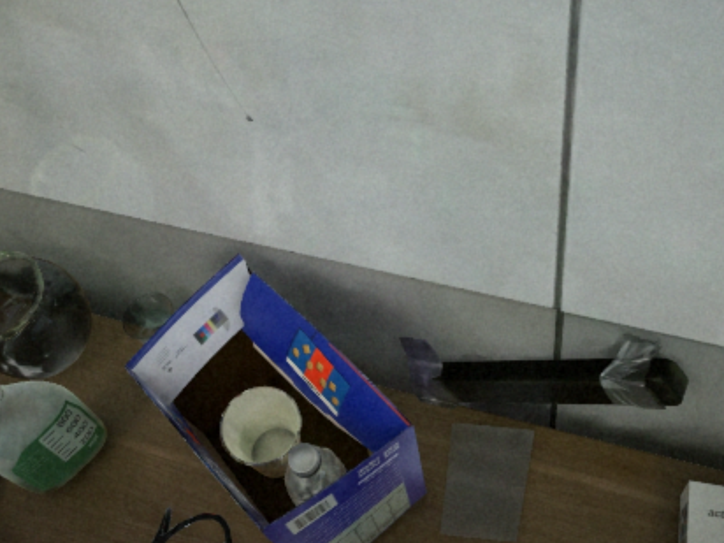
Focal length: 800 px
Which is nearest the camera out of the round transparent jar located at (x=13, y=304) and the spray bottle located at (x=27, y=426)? the spray bottle
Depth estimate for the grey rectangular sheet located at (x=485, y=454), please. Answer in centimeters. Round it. about 92 cm
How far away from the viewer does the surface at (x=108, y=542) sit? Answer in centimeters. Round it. about 95 cm
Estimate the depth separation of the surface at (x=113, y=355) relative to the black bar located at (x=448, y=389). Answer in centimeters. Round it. about 15 cm
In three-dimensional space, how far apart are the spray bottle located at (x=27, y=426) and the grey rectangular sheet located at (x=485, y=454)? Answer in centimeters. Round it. about 52 cm
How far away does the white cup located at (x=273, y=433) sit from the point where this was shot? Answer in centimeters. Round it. about 97 cm
